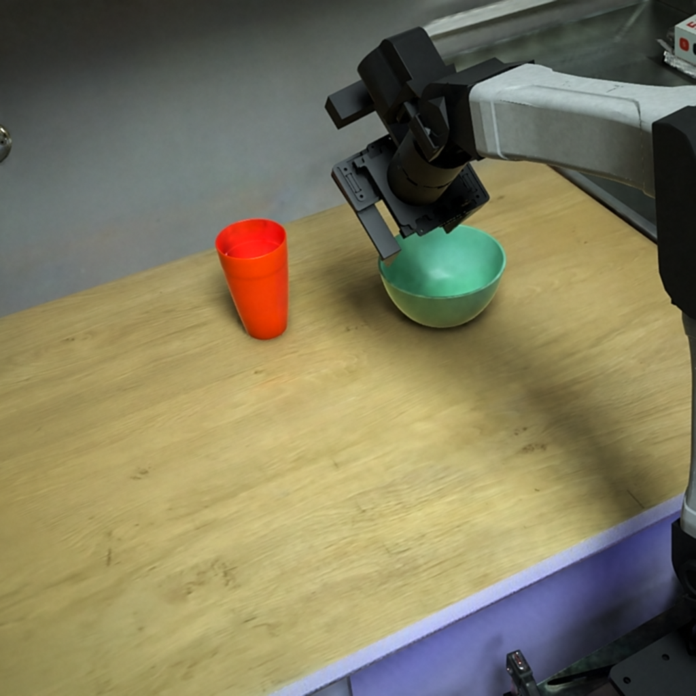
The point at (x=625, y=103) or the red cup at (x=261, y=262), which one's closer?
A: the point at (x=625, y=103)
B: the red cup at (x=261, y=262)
A: the point at (x=625, y=103)
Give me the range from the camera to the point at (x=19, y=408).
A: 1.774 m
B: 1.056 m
B: 1.056 m
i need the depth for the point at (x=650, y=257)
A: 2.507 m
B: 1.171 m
B: 1.171 m
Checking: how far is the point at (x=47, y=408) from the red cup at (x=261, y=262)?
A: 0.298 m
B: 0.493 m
A: 0.298 m
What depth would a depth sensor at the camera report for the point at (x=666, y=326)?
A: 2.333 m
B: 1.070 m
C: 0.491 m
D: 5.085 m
B: 1.070 m
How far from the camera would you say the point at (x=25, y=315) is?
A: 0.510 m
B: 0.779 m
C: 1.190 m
C: 1.190 m
